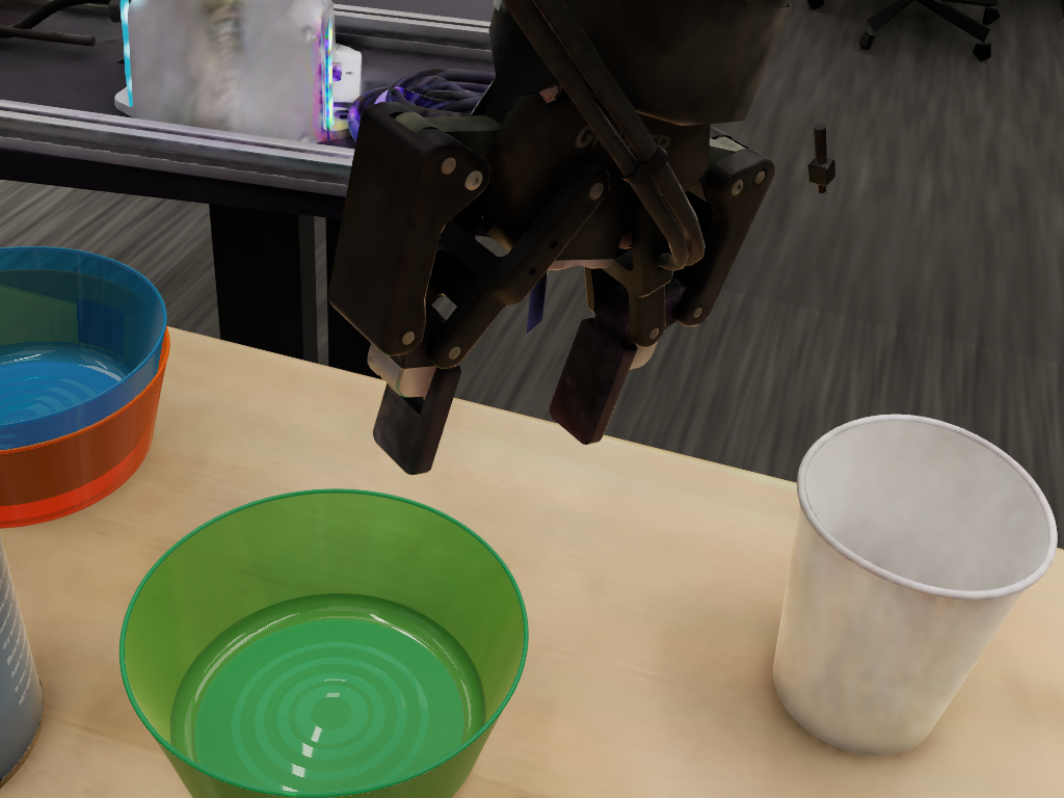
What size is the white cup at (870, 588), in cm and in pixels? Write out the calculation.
Physical size ≈ 11.0 cm
Opposite edges: (784, 707), (980, 437)
Size in pixels = √((980 - 784)² + (707 - 437)²) = 334 px
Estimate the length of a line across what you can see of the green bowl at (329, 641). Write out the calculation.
Physical size ≈ 12.2 cm
Opposite edges: (119, 643), (528, 643)
Size in pixels = 528 - 119 = 409 px
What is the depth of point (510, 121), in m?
0.299
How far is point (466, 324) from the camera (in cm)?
31.9
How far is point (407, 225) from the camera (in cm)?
28.7
